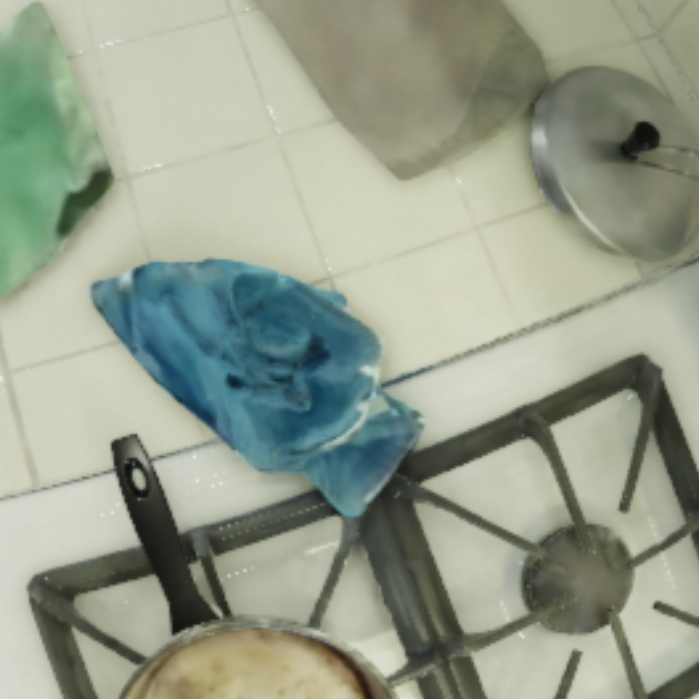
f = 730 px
### Which lies at the greater depth: the silver pot lid @ x=591, y=178 or the spot at pixel x=72, y=602? Use a full sentence.
Of the pair the silver pot lid @ x=591, y=178 and the spot at pixel x=72, y=602, the one farther out is the silver pot lid @ x=591, y=178.

### What's the distance to the spot at pixel x=152, y=107 from the camera position? Use a full sentence.
In camera coordinates, the spot at pixel x=152, y=107 has a depth of 491 millimetres.

### Estimate how far from the lens the burner grate @ x=657, y=422 is. Use a full sentence.
Seen from the camera, the burner grate @ x=657, y=422 lies at a depth of 514 millimetres.

### Compute the depth of the spot at pixel x=22, y=620 in camera coordinates. Use a full sentence.
In this image, the depth of the spot at pixel x=22, y=620 is roughly 421 millimetres.

### what is distance of the spot at pixel x=570, y=464 to the camera
Use a full sentence.
The spot at pixel x=570, y=464 sits 531 millimetres from the camera.

